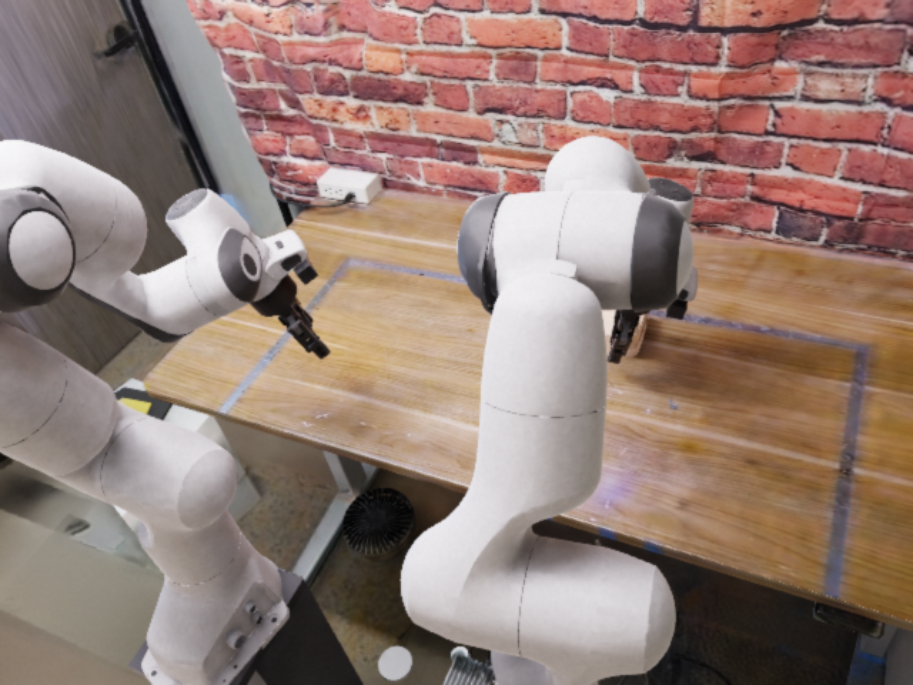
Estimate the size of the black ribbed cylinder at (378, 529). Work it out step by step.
Actual span ≈ 21.7 cm
Edges: (378, 488), (378, 561)
Apparent span = 561 − 488 = 73 px
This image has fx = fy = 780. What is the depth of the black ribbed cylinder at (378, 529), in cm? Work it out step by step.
Distance from the camera = focal length × actual span / apparent span = 780 × 21.7 / 73 = 231.9 cm
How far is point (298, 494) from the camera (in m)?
2.380
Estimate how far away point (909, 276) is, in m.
1.439
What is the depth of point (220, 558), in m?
1.016
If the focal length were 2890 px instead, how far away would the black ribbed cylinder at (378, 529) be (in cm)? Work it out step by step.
Distance from the camera = focal length × actual span / apparent span = 2890 × 21.7 / 73 = 859.1 cm
